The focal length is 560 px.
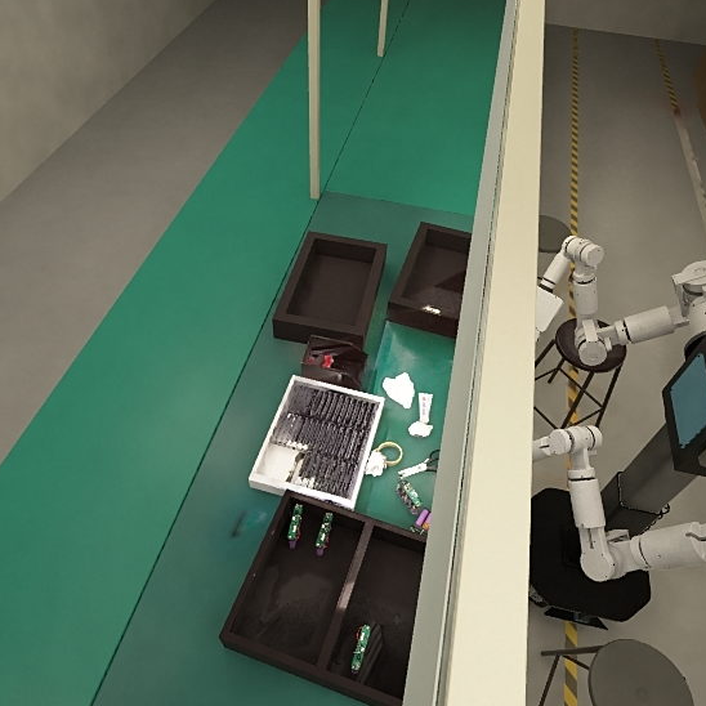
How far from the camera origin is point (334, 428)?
6.575 feet

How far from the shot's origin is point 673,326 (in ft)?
5.940

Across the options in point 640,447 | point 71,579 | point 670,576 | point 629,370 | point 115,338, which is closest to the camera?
point 71,579

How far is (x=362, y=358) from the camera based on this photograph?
2224 millimetres

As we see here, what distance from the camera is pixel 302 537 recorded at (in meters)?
1.762

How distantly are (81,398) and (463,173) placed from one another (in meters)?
2.281

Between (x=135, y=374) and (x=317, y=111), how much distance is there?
4.691 feet

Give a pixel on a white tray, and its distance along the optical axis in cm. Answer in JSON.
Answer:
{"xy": [272, 461], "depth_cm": 193.0}

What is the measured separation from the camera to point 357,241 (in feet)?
8.425

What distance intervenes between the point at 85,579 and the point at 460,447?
147.6 centimetres

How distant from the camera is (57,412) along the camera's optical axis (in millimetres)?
2039

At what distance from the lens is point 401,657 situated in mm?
1554

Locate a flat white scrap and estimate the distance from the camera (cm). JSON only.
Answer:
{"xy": [398, 393], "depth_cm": 216.1}

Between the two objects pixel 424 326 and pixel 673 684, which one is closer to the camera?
pixel 673 684

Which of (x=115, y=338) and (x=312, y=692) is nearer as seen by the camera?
(x=312, y=692)

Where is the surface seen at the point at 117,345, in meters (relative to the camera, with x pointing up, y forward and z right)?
(0.028, 2.255, -0.942)

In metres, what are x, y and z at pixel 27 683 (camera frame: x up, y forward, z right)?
(-0.886, 1.487, -0.872)

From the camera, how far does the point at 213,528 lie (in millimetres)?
1788

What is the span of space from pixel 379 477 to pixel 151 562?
2.537 feet

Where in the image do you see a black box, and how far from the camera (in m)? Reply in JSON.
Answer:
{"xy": [339, 277], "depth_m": 2.546}
